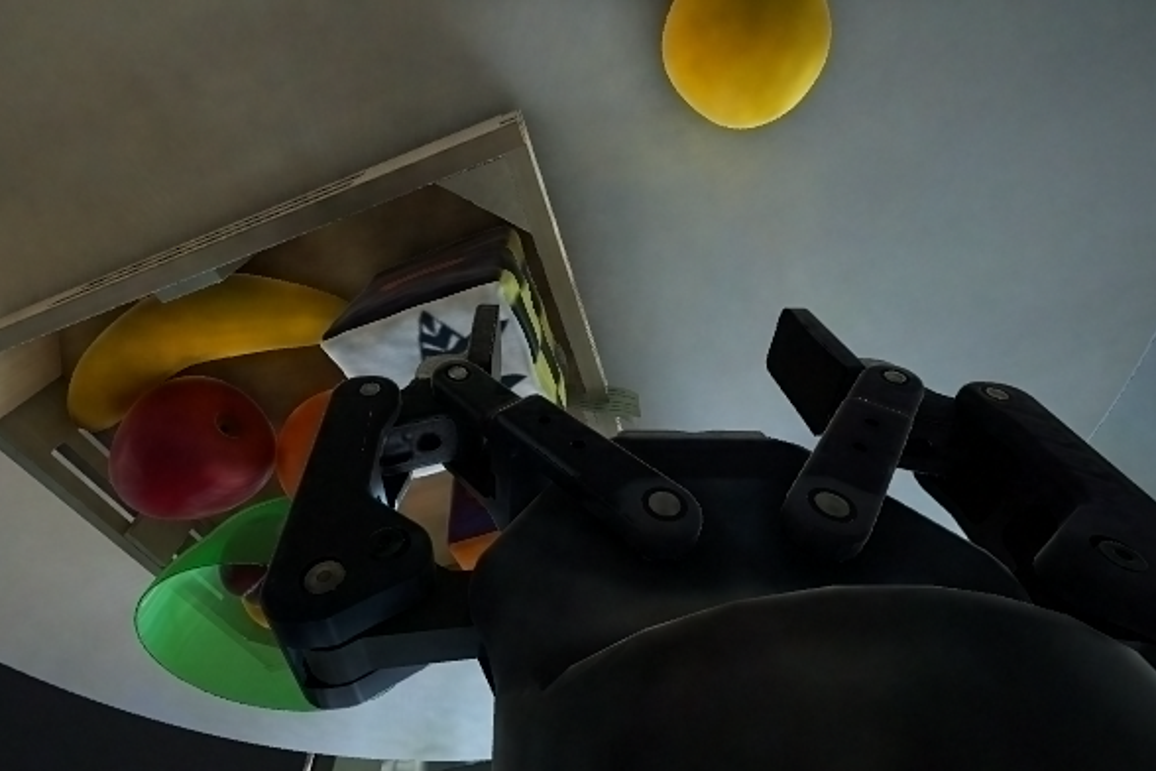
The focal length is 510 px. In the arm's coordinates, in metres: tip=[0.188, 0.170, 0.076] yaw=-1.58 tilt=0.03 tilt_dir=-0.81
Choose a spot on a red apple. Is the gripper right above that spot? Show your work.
Red apple: pixel (203, 425)
Spot straight below the gripper: (592, 227)
Error right in the image ~ -0.192 m
Error up in the image ~ -0.082 m
Image right, in the arm's axes = (cos(yaw), sin(yaw)) = (cos(-1.58), sin(-1.58)) = (-0.009, -1.000)
Image up, in the arm's axes = (-sin(yaw), cos(yaw)) = (1.000, -0.009)
Move = error right * image right + error up * image up = -0.192 * (-0.009, -1.000) + (-0.082) * (1.000, -0.009) = (-0.080, 0.193) m
New position = tip + move = (0.188, 0.170) + (-0.080, 0.193) = (0.108, 0.363) m
Distance to move = sqrt((-0.080)**2 + 0.193**2) = 0.209 m
Lined up (within 0.02 m)? 0.209 >= 0.02, so no
